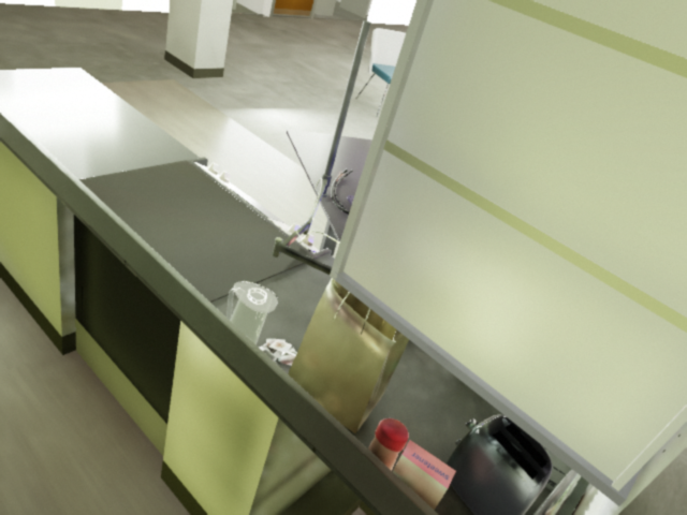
depth to the spot at pixel column 346, row 369: 1.36 metres.
depth to the clear plastic container at column 252, row 308: 1.40 metres.
depth to the spot at pixel column 63, row 224: 2.02 metres.
depth to the canister at column 388, row 435: 1.19 metres.
depth to the spot at pixel column 262, row 365: 1.38 metres.
